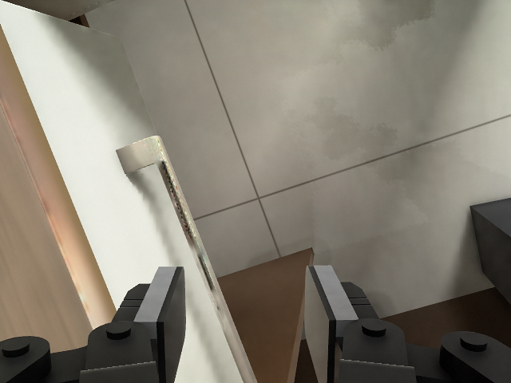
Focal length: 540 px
(1) Is the point at (81, 209) right of the gripper or left of it?
Solution: left
(2) What lateral and vertical jog brings the TCP onto the line toward the point at (144, 165) (mm)?
Solution: left 62 mm; up 4 mm
(3) need to line the fingers up with the point at (196, 375), which way, left or right?
Solution: left
(4) Seen from my wrist camera, is the point at (196, 375) above or below my line, and how far (mm)?
Solution: down 128 mm
(5) Along the tool's pointing axis, how far past the tip is the point at (81, 209) (mm)?
Solution: 134 mm
